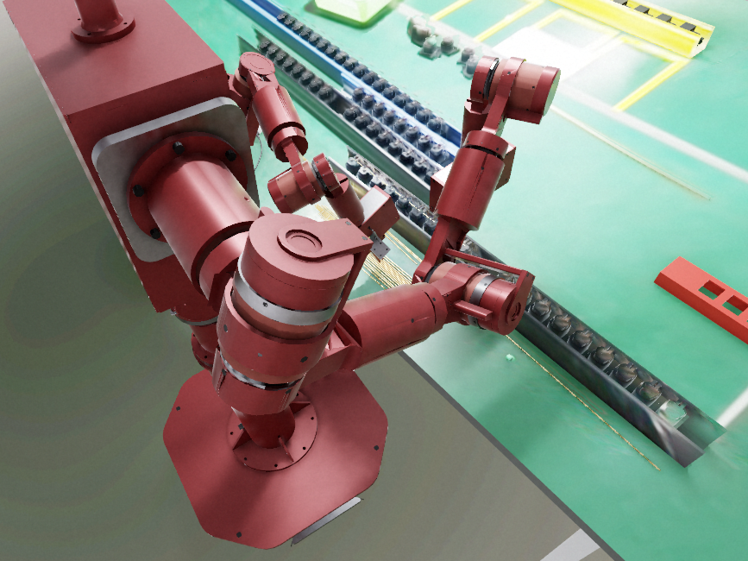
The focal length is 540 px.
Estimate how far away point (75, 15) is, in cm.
60.5
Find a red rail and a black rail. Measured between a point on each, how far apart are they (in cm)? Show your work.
Red rail: at (687, 276), depth ≈ 96.8 cm
Black rail: at (677, 419), depth ≈ 81.0 cm
Gap in the image plane ≈ 26.1 cm
Depth gap = 96.8 − 81.0 = 15.8 cm
Total distance = √(gap in the image plane² + depth gap²) = √(26.1² + 15.8²) = 30.5 cm
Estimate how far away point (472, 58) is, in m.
1.377
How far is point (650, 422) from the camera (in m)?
0.829
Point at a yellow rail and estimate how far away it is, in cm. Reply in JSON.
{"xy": [617, 14], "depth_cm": 141.5}
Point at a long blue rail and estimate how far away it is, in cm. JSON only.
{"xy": [307, 51], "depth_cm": 150.0}
